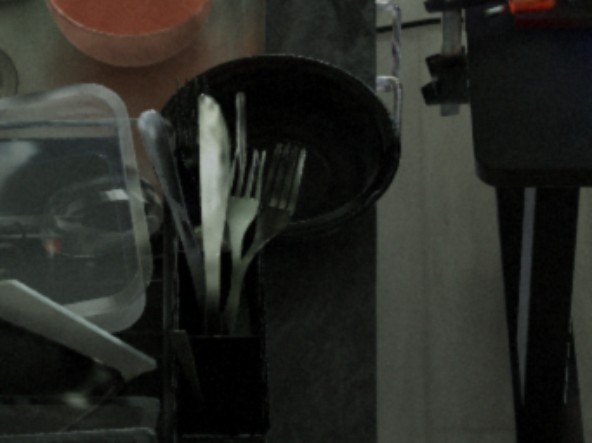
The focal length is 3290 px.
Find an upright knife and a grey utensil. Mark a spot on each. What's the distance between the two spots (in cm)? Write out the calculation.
Upright knife: at (217, 204), depth ≈ 221.0 cm
Grey utensil: at (160, 139), depth ≈ 221.1 cm
Difference across the image ≈ 5.8 cm
Depth difference = 221.1 - 221.0 = 0.1 cm
Total distance = √(difference across the image² + depth difference²) = √(5.8² + 0.1²) = 5.8 cm
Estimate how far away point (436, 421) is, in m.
3.38
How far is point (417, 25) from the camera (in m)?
3.79
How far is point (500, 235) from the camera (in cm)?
344.5
